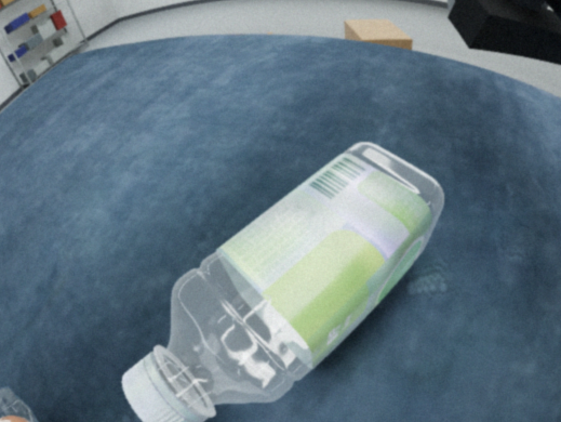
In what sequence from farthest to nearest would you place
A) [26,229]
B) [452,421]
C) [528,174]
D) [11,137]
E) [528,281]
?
1. [11,137]
2. [26,229]
3. [528,174]
4. [528,281]
5. [452,421]

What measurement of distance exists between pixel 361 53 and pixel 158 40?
1.250ft

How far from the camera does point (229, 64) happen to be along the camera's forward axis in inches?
13.68

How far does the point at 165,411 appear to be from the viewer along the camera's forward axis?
87 mm

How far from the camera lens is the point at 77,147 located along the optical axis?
28.7cm

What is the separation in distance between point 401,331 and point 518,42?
0.549ft

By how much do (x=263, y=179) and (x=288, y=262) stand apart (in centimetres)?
11.4

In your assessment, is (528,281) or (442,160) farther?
(442,160)

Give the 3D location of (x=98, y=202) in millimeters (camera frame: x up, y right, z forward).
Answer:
(8, -147, 222)

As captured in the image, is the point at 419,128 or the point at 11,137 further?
the point at 11,137

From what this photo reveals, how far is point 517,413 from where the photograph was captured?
0.317 ft

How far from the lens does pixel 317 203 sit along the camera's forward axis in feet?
0.40

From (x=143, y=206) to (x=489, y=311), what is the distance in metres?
0.23

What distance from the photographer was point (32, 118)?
392 mm

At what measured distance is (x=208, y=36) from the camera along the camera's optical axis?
44.3 centimetres

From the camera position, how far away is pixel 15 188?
10.43 inches

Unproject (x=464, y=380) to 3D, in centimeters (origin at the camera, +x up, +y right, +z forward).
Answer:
(-7.8, 8.9, 11.5)

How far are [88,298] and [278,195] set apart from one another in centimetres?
14.2

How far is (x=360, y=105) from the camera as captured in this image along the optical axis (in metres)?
0.26

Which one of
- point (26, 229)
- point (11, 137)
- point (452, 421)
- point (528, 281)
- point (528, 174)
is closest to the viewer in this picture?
point (452, 421)

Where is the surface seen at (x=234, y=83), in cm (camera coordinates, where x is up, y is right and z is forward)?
(13.6, -4.8, 31.0)

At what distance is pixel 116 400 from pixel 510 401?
202 millimetres

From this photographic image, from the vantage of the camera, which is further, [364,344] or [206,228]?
[206,228]
